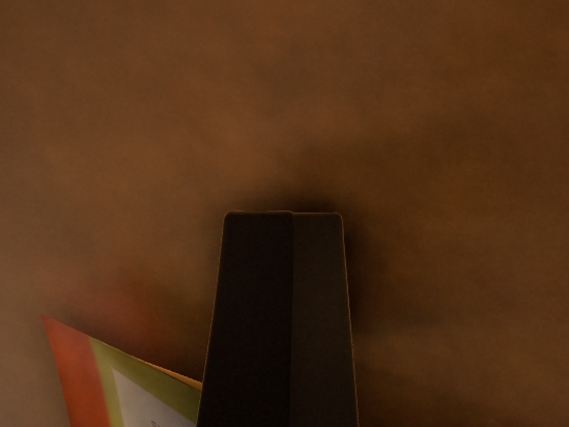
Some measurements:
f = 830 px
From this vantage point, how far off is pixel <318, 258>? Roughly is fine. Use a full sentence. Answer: Pixel <318, 258> is at a depth of 8 centimeters.
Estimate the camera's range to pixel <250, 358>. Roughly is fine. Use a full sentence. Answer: The scene depth at pixel <250, 358> is 7 centimeters.
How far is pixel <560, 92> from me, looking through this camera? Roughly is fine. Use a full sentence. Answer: Relative to the camera, pixel <560, 92> sits at a depth of 6 centimeters.
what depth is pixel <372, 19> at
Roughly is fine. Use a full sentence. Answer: From the viewpoint of this photo, pixel <372, 19> is 7 centimeters away.
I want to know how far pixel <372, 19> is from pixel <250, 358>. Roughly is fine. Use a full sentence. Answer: Between pixel <372, 19> and pixel <250, 358>, the distance is 3 centimeters.
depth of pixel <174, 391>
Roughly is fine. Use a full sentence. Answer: The picture puts pixel <174, 391> at a depth of 10 centimeters.
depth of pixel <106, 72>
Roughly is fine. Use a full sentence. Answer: Pixel <106, 72> has a depth from the camera of 9 centimeters.
